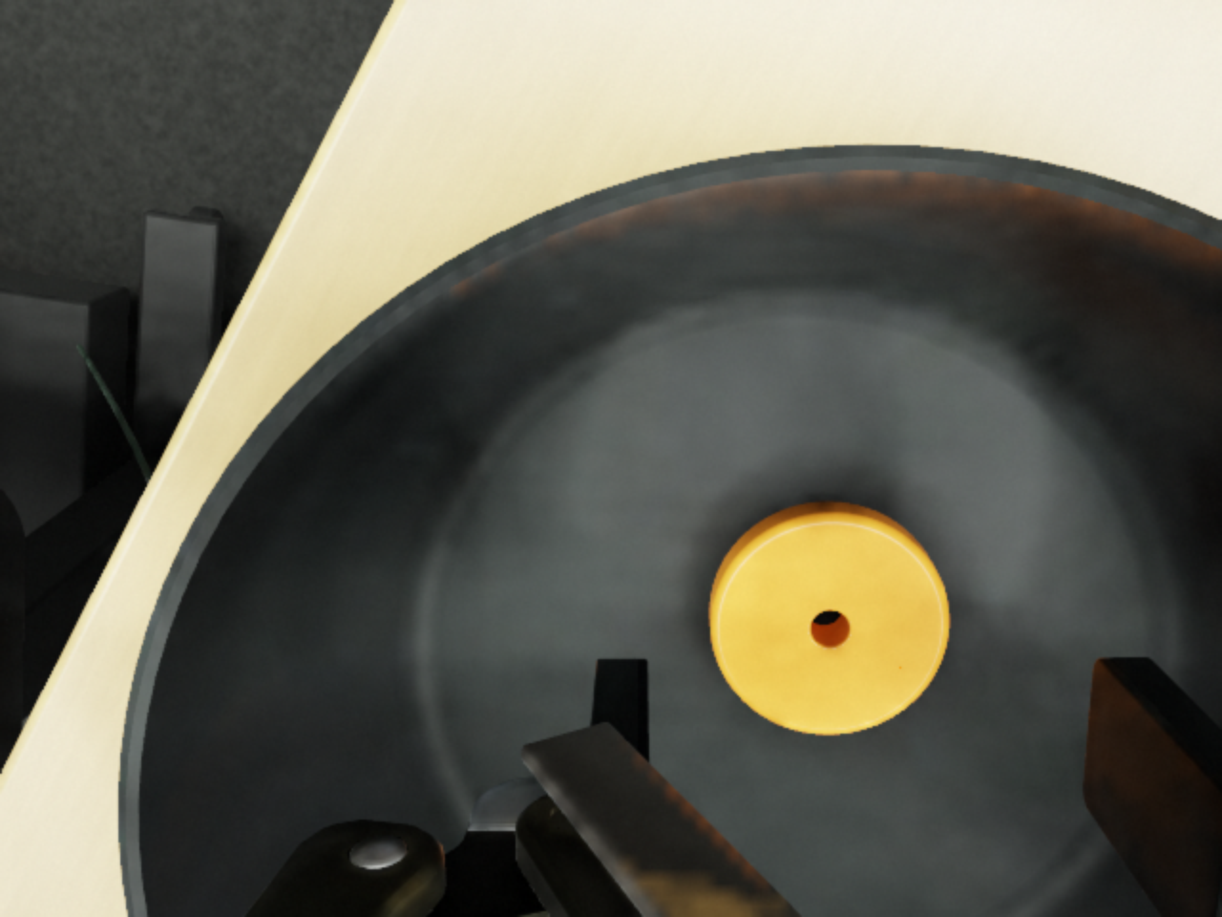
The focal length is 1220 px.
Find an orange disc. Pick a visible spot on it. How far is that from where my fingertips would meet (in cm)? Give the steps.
Where the fingertips would meet: pixel (860, 712), depth ≈ 16.8 cm
Orange disc: pixel (841, 694), depth ≈ 19.7 cm
Forward = object depth − fingertip depth = 19.7 − 16.8 = 2.9 cm
Right of the fingertips ≈ 0.3 cm
Down from the fingertips ≈ 0.3 cm
Total distance = √(forward² + right² + down²) = √(2.9² + 0.3² + 0.3²) = 2.9 cm
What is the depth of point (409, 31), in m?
0.188
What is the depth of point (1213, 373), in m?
0.163
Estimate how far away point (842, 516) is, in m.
0.190
